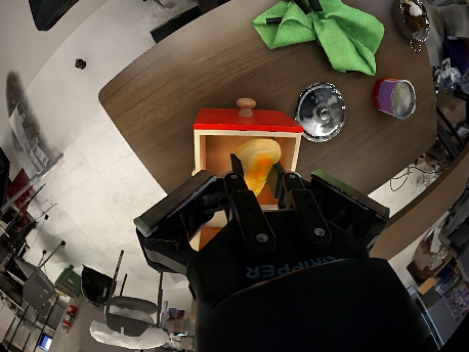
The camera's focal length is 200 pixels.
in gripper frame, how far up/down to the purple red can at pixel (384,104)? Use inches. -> up 2.0 inches
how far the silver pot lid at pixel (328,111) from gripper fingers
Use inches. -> 7.4 inches
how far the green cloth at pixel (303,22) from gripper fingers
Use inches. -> 8.0 inches
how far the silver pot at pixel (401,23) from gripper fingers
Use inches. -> 15.0 inches
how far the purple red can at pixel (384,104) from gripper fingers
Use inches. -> 10.6 inches
